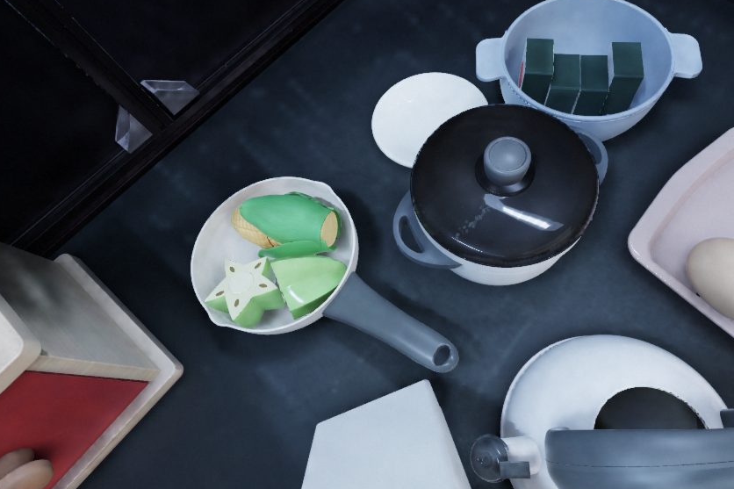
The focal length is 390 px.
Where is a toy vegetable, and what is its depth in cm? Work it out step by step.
Pixel: (313, 220)
Edge pixels: (235, 230), (340, 218)
Apparent size = sqrt((340 - 235)^2 + (230 - 218)^2) = 106 px
True size: about 7.4 cm
Distance = focal length * true size / apparent size = 390 * 7.4 / 106 = 27.2 cm
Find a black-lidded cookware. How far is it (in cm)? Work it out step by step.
Pixel: (485, 199)
Edge pixels: (410, 185), (599, 185)
Apparent size = 599 - 410 = 189 px
True size: about 11.1 cm
Distance = focal length * true size / apparent size = 390 * 11.1 / 189 = 22.9 cm
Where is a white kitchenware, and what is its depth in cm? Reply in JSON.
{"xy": [656, 471], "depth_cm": 12.7}
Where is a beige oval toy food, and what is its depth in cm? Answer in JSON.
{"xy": [726, 261], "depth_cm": 23.1}
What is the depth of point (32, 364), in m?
0.190
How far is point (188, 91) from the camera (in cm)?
32.8
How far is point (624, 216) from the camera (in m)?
0.290
